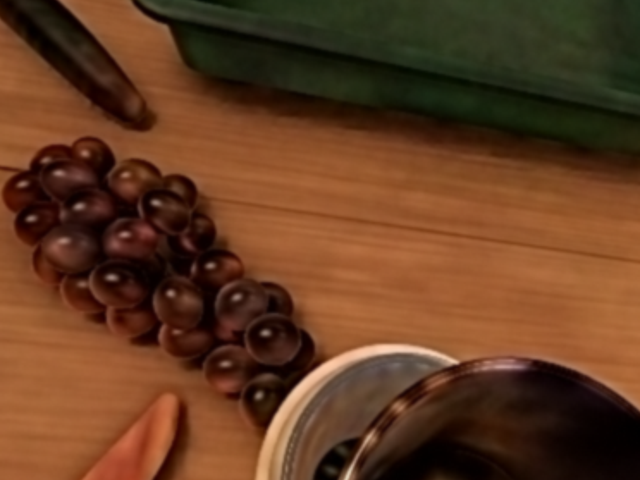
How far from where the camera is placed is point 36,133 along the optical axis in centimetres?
31.1

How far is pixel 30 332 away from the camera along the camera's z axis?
0.268 meters

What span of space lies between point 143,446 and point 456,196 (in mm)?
205

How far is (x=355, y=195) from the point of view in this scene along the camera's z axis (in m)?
0.318

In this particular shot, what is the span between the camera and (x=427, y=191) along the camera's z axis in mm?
325

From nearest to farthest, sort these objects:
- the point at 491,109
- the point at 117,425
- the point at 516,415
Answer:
the point at 516,415, the point at 117,425, the point at 491,109

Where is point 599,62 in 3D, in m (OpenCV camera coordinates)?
(0.189, -0.119, 0.379)

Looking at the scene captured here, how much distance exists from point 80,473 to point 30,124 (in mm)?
177

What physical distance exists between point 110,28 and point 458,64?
7.81 inches

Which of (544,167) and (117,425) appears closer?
(117,425)

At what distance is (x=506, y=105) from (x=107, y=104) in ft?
0.700

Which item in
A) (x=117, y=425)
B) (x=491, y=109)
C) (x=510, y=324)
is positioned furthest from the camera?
(x=491, y=109)

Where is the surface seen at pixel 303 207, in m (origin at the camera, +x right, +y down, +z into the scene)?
(-0.008, -0.017, 0.311)

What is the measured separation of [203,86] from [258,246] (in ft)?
0.338

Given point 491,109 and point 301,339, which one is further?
point 491,109

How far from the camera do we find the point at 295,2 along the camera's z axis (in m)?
0.365

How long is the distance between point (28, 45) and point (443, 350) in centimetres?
27.6

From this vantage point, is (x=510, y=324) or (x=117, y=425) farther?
(x=510, y=324)

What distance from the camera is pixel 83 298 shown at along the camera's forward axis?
257 mm

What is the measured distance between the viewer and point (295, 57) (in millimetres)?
309

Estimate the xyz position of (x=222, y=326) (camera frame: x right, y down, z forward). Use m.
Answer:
(-0.043, 0.039, 0.259)

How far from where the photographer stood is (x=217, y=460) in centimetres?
25.3

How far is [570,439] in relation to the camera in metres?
0.127
